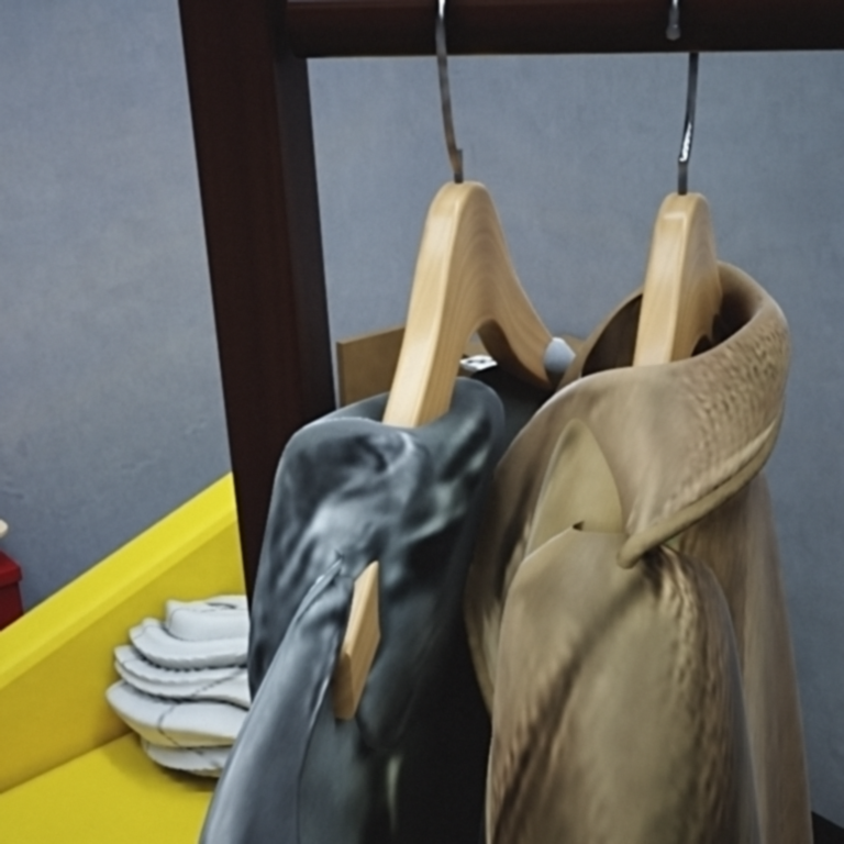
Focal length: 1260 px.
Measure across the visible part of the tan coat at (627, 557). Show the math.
Actual span ≈ 12.1 cm
Opposite edges: (470, 565), (779, 551)
Span in the image = √((779 − 470)² + (565 − 551)²) = 309 px
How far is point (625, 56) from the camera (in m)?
2.023
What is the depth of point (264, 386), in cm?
48.0
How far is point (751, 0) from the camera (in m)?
0.396
